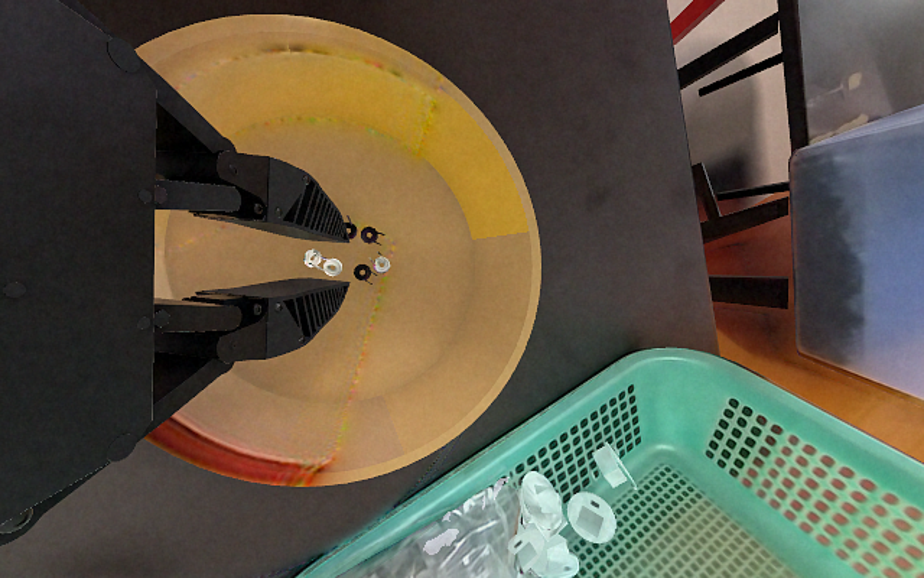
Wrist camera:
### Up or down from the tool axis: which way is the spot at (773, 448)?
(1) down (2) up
(1)

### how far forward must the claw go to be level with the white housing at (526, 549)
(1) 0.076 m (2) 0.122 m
(1)

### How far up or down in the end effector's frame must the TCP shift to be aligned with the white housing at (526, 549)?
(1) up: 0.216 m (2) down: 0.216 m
(2)

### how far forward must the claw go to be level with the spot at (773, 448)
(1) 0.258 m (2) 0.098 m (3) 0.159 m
(2)

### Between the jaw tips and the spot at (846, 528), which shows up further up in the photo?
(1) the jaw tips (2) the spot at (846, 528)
(1)

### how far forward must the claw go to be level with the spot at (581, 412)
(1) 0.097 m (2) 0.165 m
(1)

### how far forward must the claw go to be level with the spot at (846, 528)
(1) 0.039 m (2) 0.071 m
(2)

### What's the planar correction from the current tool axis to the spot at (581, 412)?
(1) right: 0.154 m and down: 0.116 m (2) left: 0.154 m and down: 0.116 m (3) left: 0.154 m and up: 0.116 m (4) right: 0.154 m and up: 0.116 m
(1)

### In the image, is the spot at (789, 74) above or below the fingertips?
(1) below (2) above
(2)

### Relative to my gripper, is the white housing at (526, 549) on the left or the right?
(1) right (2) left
(1)

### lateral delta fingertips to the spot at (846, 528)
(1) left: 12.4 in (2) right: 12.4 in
(2)

